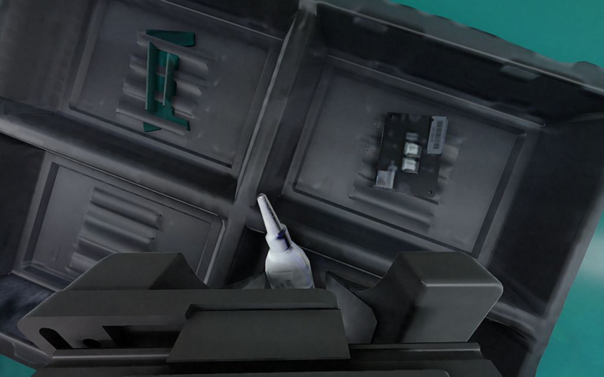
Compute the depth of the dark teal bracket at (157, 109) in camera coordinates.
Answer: about 0.174m
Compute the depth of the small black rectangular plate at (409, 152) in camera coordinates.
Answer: about 0.149m
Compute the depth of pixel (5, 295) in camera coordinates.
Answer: about 0.166m
